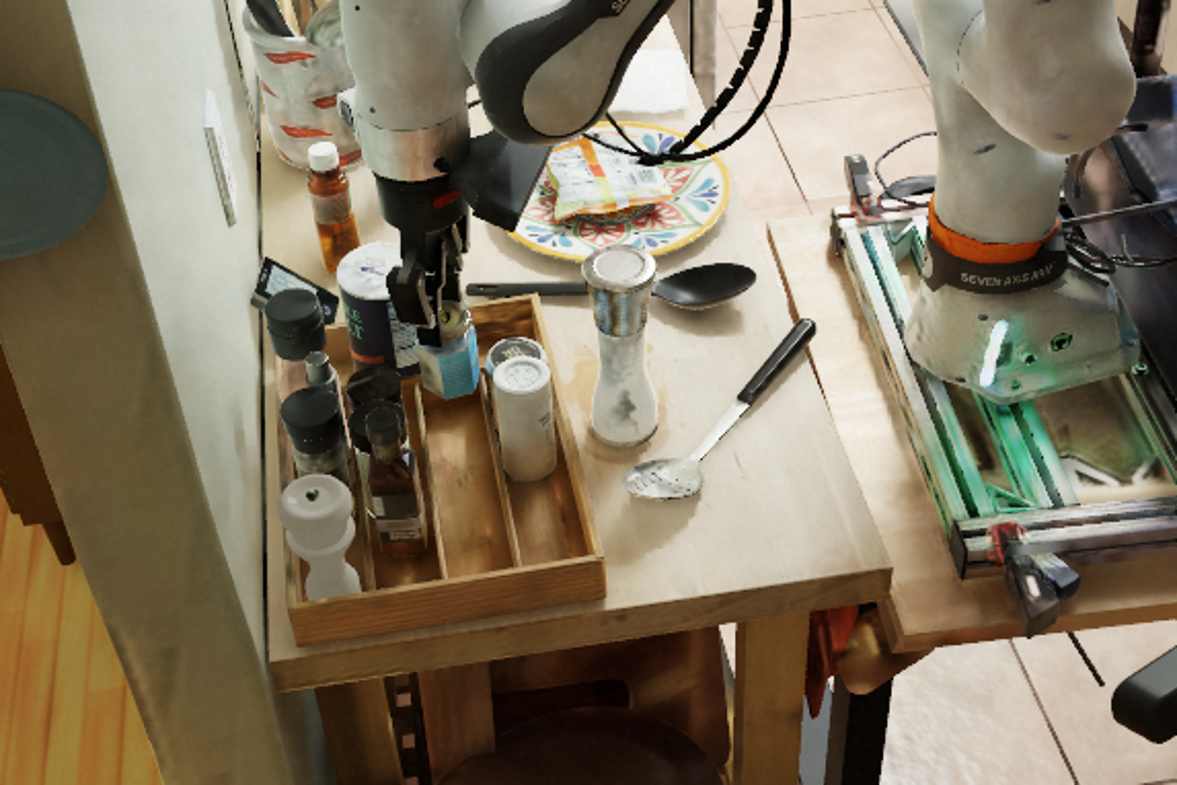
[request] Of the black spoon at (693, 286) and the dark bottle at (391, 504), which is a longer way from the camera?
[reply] The farther one is the black spoon.
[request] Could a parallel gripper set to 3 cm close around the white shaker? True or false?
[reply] false
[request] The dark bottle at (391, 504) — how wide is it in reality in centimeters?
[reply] roughly 4 cm
